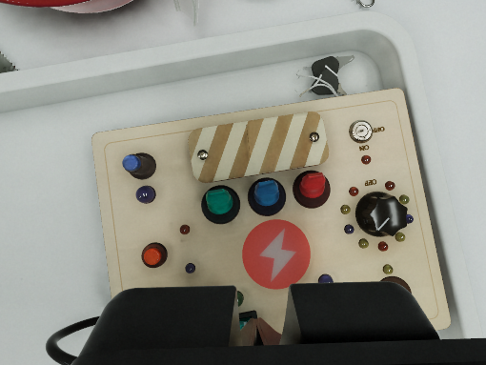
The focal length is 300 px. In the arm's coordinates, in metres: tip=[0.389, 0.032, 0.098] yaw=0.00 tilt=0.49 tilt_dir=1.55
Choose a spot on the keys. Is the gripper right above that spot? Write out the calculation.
Keys: pixel (326, 68)
Where the gripper would land: (254, 306)
Error right in the picture ≈ 0.053 m
Error up in the picture ≈ 0.153 m
Picture right, in the arm's axes = (cos(yaw), sin(yaw)) = (cos(0.00), sin(0.00)) = (1.000, 0.000)
Picture up, in the arm's axes = (-sin(yaw), cos(yaw)) = (0.000, 1.000)
Move = error right * picture right + error up * picture up = 0.053 * (1.000, 0.000) + 0.153 * (0.000, 1.000) = (0.053, 0.153) m
New position = tip + move = (0.389, 0.032) + (0.053, 0.153) = (0.442, 0.185) m
Distance to move = sqrt(0.053^2 + 0.153^2) = 0.162 m
Lined up (within 0.02 m)? 0.162 >= 0.02, so no
